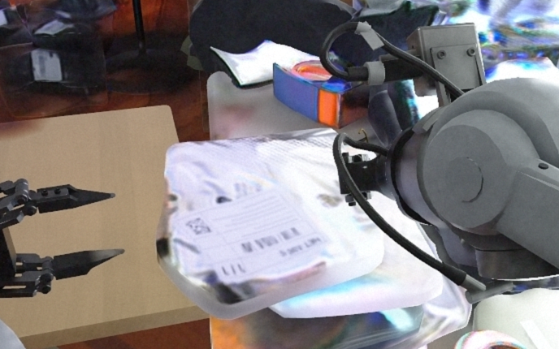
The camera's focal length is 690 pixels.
What's the spatial distance between the spot at [242, 207] and the spot at [367, 319]? Use centimeters. No need to be exact. Leave out the unit. -> 14
Distance of the spot at [513, 300] from the lens? Use centimeters. No need to be exact. Leave out the unit. -> 71
the depth at the spot at [214, 309]? Use centimeters. No need to be exact. Leave out the unit. -> 52
